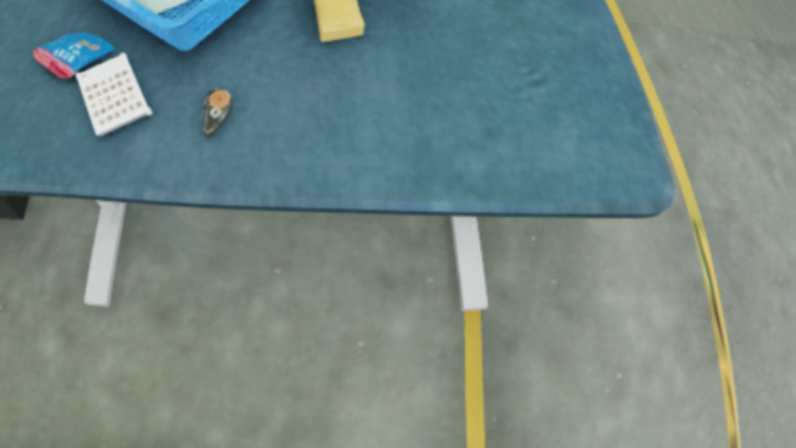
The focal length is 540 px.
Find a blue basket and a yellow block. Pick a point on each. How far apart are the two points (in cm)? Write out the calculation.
Blue basket: at (179, 27), depth ≈ 79.4 cm
Yellow block: at (337, 19), depth ≈ 91.1 cm
Difference across the image ≈ 24.4 cm
Depth difference = 91.1 - 79.4 = 11.7 cm
Total distance = √(difference across the image² + depth difference²) = √(24.4² + 11.7²) = 27.1 cm
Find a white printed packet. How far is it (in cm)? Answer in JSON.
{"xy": [106, 106], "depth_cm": 81.2}
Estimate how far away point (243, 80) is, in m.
0.869
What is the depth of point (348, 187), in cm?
77.0
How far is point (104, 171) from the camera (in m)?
0.765
